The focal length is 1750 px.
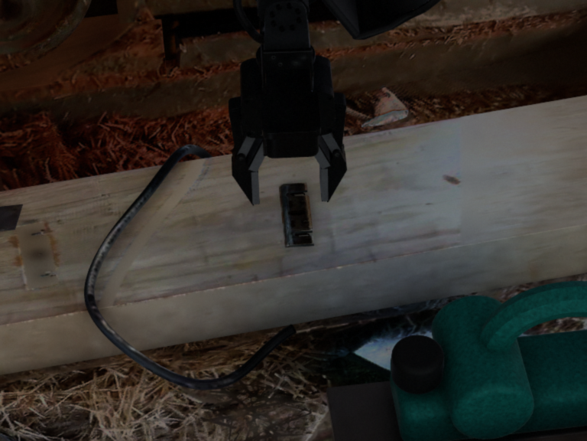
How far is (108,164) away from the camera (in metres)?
2.769

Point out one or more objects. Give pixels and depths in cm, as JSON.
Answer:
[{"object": "scrap", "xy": [401, 114], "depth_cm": 289.6}, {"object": "dark slotted plate", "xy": [300, 224], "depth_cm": 160.0}, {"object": "black cord", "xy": [119, 227], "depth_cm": 158.0}]

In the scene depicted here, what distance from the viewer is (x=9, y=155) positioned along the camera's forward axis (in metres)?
2.720

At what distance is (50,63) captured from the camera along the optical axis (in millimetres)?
2842

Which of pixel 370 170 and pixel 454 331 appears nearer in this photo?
pixel 454 331

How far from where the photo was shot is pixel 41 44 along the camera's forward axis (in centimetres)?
256.2

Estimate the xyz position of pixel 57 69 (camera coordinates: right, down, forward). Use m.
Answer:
(-0.382, -0.244, 2.830)

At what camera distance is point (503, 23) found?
115.07 inches

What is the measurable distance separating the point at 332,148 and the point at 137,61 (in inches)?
53.85

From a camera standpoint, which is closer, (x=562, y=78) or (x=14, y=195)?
(x=14, y=195)

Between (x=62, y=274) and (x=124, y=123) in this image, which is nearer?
(x=62, y=274)

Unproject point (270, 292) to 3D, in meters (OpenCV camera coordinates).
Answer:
(-0.021, 0.065, 1.570)

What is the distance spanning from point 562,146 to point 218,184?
33.0 centimetres

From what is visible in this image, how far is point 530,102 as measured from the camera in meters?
2.977

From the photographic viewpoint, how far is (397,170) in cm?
165.3

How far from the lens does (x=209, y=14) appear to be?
300.3 centimetres

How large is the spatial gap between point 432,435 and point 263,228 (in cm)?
26.2

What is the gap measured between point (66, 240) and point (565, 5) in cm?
154.4
